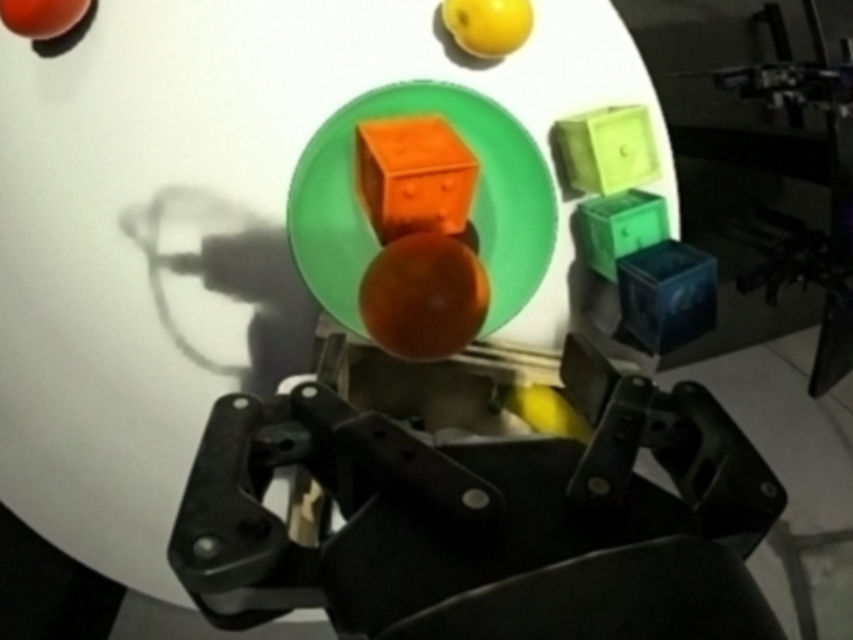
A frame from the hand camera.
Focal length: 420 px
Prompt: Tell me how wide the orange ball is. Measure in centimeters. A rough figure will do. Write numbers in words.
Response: seven centimetres

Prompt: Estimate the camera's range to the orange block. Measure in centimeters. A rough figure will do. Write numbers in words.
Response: twenty centimetres

